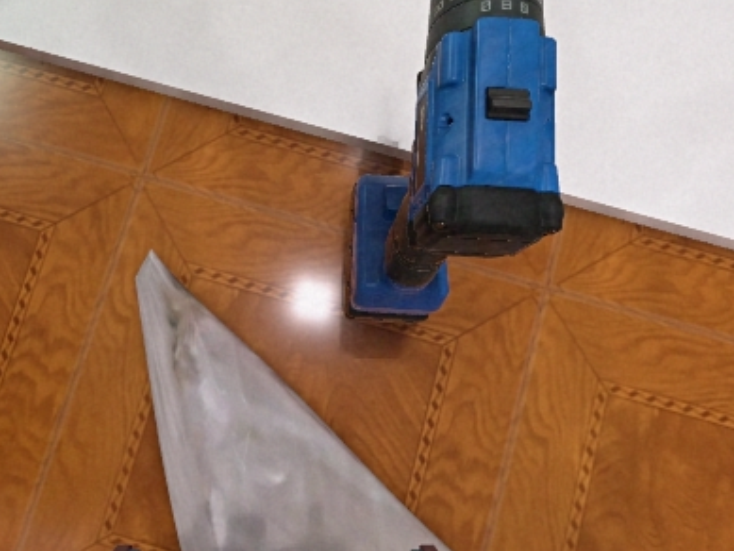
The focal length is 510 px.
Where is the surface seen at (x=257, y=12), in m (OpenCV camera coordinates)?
(-0.114, -0.254, 0.504)

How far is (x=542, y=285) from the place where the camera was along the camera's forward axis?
0.52m

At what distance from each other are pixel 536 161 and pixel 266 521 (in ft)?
1.15

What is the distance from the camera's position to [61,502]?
405 millimetres

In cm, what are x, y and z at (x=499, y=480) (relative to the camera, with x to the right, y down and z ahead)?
(11.3, 18.8, 47.3)

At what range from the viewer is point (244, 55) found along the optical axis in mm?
493

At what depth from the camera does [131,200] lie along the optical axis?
46.8 cm

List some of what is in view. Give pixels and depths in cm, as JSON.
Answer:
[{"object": "blue power drill", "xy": [493, 4], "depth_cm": 23.8}]

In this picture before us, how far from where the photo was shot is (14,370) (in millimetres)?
419

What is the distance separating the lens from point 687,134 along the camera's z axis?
54.6 centimetres

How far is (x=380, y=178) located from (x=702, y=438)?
0.38m

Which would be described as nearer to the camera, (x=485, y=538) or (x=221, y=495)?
(x=221, y=495)

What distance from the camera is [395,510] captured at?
1.457ft

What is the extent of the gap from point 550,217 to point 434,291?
17.3cm

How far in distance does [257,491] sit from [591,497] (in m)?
0.30

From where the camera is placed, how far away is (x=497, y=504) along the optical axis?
1.538 ft

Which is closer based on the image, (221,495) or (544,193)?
(544,193)
